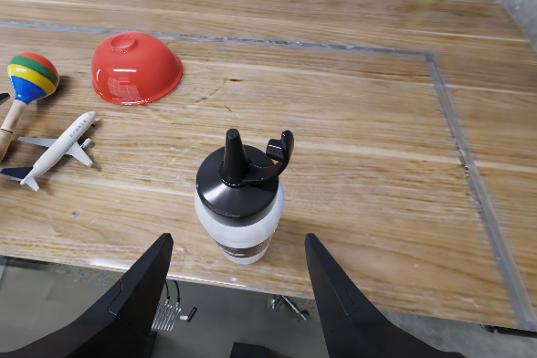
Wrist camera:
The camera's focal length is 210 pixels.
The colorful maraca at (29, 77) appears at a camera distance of 324 millimetres.
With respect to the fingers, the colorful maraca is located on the left.
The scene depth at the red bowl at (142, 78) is 338 millimetres.
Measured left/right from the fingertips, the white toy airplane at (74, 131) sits 257 millimetres left.
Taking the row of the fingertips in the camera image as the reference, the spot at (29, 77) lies above it.
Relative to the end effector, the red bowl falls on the left.
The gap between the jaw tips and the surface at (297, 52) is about 445 millimetres.
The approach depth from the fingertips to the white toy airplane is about 214 millimetres.
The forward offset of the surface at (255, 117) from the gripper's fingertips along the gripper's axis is 269 millimetres.
